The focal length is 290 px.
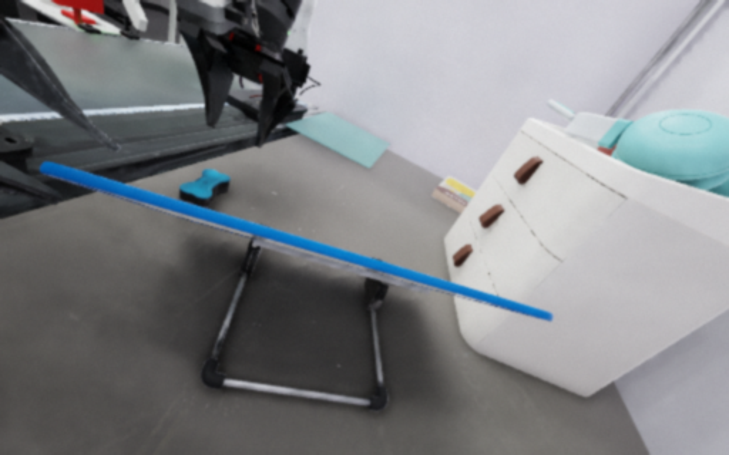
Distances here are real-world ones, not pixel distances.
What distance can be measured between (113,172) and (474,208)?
52.4cm

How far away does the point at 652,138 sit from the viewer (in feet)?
0.854

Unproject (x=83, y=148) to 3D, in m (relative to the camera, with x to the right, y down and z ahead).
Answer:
(-0.357, -0.100, 0.375)

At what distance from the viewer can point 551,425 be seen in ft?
1.058

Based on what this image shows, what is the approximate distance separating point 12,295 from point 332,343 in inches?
9.84

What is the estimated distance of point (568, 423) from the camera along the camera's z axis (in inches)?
13.20

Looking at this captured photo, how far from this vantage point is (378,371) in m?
0.281

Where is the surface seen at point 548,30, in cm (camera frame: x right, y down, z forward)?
(47.9, -51.2, 76.6)

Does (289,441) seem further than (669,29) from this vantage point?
No

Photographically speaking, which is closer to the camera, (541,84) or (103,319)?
(103,319)

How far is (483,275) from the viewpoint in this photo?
1.269 ft

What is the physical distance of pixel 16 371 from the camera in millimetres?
187

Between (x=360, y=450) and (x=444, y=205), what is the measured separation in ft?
1.945

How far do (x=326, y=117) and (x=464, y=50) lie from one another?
17.51 inches

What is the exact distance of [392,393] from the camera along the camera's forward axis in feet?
0.911

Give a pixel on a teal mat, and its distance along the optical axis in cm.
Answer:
[360,141], 87.5 cm

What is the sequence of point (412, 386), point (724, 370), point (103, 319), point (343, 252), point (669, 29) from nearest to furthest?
point (343, 252) → point (103, 319) → point (412, 386) → point (724, 370) → point (669, 29)

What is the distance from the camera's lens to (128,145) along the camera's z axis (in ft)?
1.369

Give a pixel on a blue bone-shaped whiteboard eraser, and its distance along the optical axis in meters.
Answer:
(202, 189), 0.374 meters
